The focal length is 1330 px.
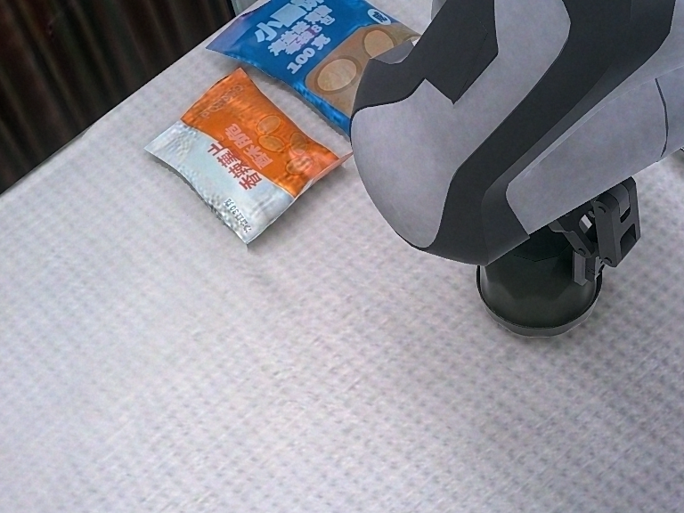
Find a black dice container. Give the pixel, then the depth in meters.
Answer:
(528,329), 0.857 meters

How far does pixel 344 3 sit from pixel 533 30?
2.038 ft

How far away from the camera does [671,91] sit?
1.765 feet

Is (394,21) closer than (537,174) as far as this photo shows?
No

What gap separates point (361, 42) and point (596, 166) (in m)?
0.471

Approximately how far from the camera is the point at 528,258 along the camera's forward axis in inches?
32.26

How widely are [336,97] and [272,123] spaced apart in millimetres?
50

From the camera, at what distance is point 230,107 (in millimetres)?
989

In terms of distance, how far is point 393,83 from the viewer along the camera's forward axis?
1.703 ft

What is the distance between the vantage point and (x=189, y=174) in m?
0.964

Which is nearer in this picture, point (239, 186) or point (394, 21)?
point (239, 186)

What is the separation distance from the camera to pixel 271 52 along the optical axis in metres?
1.001

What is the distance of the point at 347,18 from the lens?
999 mm

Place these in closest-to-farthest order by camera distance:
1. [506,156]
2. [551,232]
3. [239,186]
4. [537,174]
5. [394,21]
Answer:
[506,156] → [537,174] → [551,232] → [239,186] → [394,21]

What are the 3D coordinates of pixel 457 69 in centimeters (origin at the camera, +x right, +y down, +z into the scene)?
(4.0, -6.5, 46.1)

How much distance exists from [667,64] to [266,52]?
63.1 centimetres

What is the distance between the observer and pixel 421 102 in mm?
498

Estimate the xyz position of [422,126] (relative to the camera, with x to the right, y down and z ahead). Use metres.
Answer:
(0.031, -0.049, 0.505)
